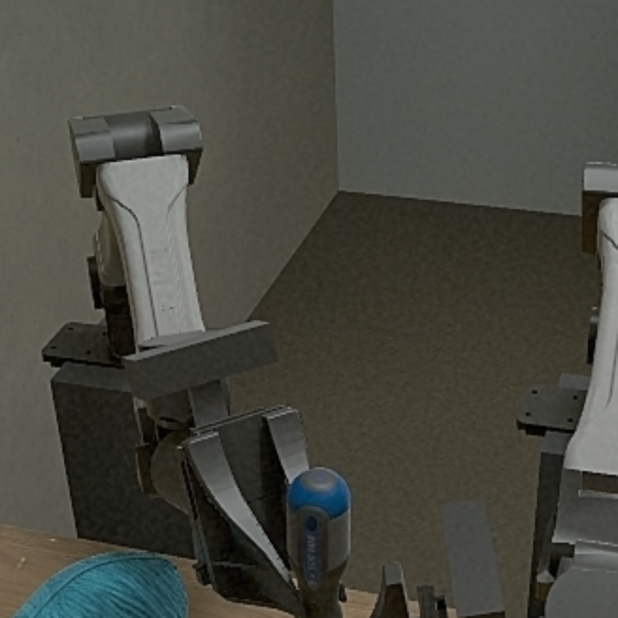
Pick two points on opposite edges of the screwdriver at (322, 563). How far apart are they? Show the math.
True size ~ 3.0 cm
Edges: (290, 563), (346, 563)
Size in the image = 346 - 290 = 56 px
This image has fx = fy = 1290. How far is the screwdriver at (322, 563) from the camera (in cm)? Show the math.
Distance = focal length * true size / size in the image = 1290 * 3.0 / 56 = 69.1 cm
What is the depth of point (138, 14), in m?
2.342
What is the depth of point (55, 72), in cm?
208.6
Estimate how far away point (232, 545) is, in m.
0.774
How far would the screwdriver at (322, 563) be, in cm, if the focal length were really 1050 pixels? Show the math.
Distance = focal length * true size / size in the image = 1050 * 3.0 / 56 = 56.2 cm
